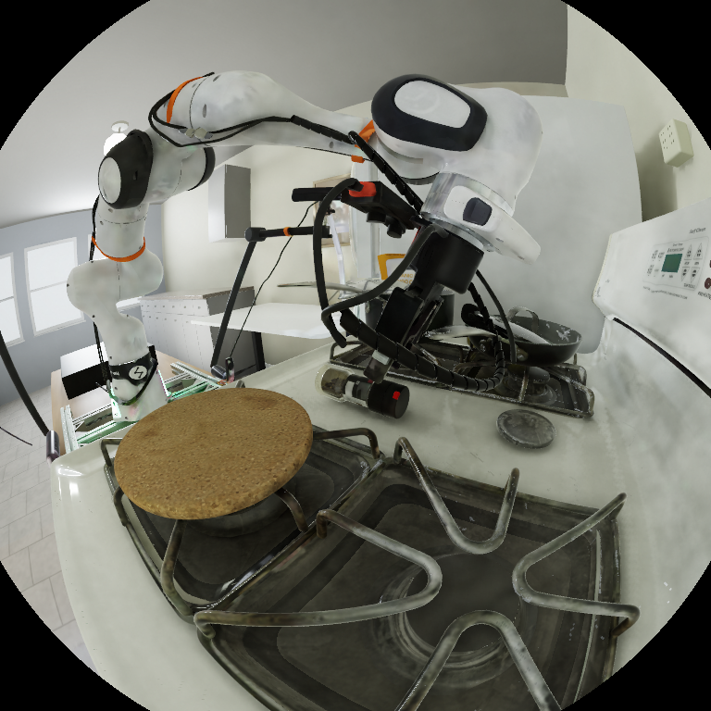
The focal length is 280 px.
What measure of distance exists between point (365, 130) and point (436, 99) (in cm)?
14.5

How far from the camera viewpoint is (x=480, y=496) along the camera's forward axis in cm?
19.6

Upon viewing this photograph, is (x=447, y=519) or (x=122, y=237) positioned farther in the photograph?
(x=122, y=237)

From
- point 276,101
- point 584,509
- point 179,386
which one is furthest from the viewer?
point 179,386

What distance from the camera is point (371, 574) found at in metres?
0.153

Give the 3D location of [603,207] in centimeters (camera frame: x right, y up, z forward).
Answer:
(53.0, 31.6, 38.0)

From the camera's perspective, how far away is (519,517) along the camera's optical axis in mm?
175

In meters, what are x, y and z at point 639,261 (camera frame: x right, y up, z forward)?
(0.386, 0.128, 0.230)

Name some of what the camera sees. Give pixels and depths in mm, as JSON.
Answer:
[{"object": "frying pan", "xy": [565, 342], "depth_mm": 401}, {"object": "burner cap", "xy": [524, 425], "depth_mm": 269}, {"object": "pepper grinder", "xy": [335, 383], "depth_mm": 344}, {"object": "cork mat", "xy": [221, 449], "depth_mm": 189}, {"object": "grate", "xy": [454, 532], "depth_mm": 129}]

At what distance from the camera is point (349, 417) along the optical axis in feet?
1.080

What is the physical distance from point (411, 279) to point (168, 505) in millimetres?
586

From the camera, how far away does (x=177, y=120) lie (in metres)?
0.213

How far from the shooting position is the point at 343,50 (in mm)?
930

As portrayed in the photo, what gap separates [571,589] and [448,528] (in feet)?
0.397

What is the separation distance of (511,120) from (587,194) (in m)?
0.438

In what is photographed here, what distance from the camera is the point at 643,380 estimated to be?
231 mm

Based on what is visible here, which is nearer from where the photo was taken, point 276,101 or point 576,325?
point 276,101

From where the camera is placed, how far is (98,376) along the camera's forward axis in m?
0.770
